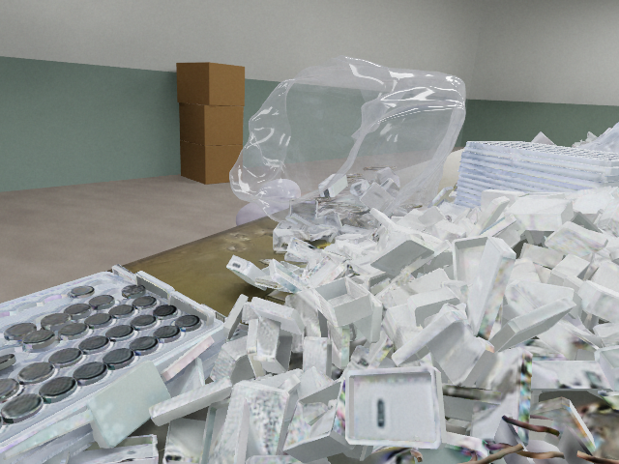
(1) What's the depth to the clear plastic bag at pixel (397, 156)?
A. 107cm
B. 60cm
C. 34cm
Solution: C
(2) The white plastic case at pixel (243, 266) or the point at (572, 235), farther from camera?
A. the white plastic case at pixel (243, 266)
B. the point at (572, 235)
Solution: A
(3) Could you estimate how far the point at (488, 226) is from the camera?
A. 12cm
B. 47cm
C. 24cm
D. 94cm
Solution: C
(4) What is the distance between the camera and the point at (312, 265)?
A. 29cm
B. 58cm
Solution: A
